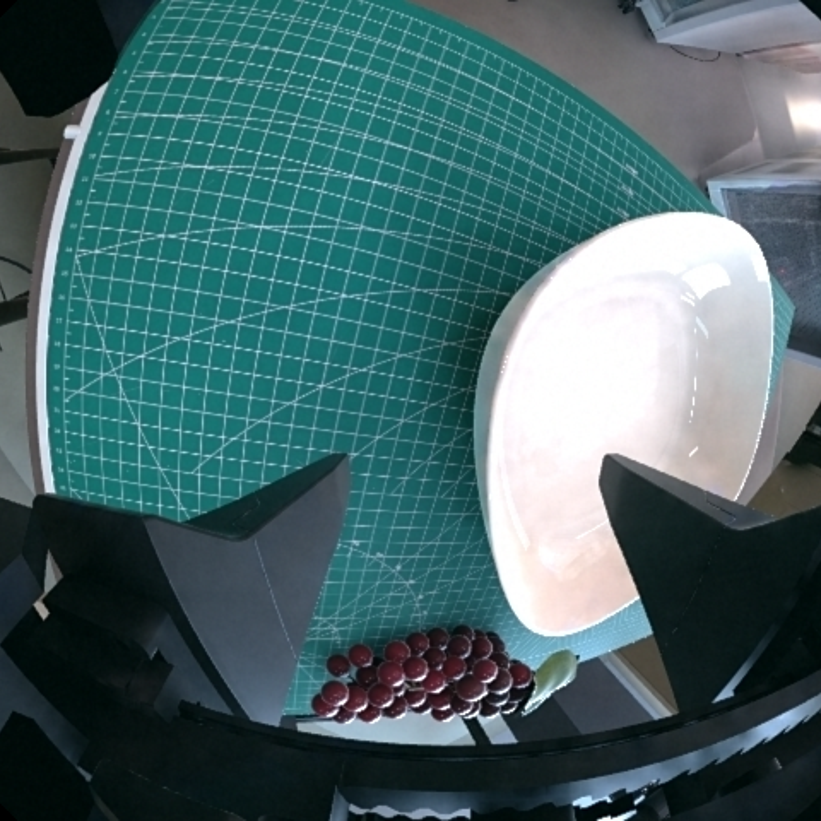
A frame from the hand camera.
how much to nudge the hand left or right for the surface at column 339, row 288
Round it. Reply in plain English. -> For the surface at column 339, row 288: 2 inches to the left.
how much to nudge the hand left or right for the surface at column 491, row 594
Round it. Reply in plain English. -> For the surface at column 491, row 594: 1 inch to the right.
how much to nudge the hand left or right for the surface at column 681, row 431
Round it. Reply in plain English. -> For the surface at column 681, row 431: 7 inches to the right.
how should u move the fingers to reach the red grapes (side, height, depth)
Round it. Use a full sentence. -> It needs 0 inches to the left, 7 inches down and 2 inches forward.
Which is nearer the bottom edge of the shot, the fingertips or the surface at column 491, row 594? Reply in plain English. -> The surface at column 491, row 594 is nearer the bottom of the shot than the fingertips.
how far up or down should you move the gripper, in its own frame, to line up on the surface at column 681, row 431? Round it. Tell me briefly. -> You'd move 2 inches down.
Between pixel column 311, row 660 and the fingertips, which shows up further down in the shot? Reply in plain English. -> In the shot, pixel column 311, row 660 appears further down.
